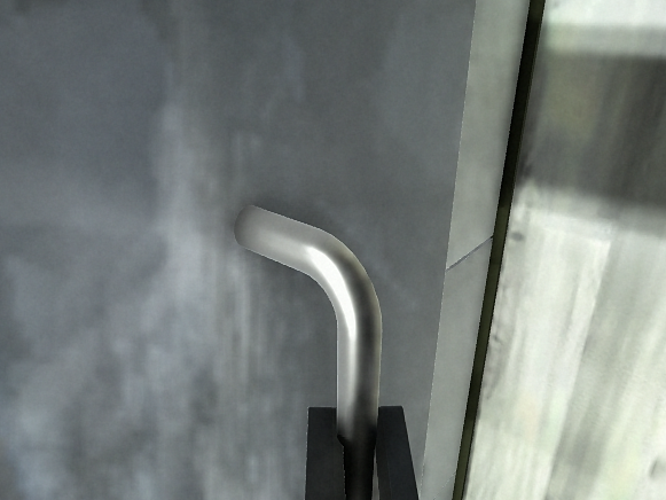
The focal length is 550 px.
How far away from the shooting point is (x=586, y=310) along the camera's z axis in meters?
0.775

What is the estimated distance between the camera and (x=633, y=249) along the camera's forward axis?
70.8 centimetres

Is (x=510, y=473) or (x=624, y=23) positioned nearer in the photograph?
(x=624, y=23)

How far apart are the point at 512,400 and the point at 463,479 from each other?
0.218 metres

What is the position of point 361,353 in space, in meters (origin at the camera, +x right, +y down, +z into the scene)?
(0.005, 0.017, 0.087)

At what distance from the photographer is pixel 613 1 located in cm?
63.4

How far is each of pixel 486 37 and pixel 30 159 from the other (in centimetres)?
62.3

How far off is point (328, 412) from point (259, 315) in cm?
2.3

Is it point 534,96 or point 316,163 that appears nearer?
point 316,163

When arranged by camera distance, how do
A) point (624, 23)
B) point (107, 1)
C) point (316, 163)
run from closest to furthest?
point (107, 1) < point (316, 163) < point (624, 23)

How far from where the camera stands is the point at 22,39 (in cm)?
6.2

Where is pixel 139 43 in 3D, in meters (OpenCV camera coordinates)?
(-0.026, -0.028, 0.073)

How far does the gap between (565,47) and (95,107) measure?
2.383ft

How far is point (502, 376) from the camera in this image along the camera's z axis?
0.904m

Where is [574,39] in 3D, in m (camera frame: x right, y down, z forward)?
(0.295, -0.256, 0.672)

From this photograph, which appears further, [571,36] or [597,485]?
[597,485]

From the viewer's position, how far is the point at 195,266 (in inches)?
3.63

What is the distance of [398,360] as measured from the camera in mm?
167

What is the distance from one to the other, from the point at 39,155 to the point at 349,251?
0.147 feet

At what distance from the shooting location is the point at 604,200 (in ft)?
2.333

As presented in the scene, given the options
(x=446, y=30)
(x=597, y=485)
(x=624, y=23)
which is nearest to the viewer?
(x=446, y=30)

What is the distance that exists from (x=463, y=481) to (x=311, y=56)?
1.061 meters

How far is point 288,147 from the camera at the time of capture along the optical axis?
0.333ft
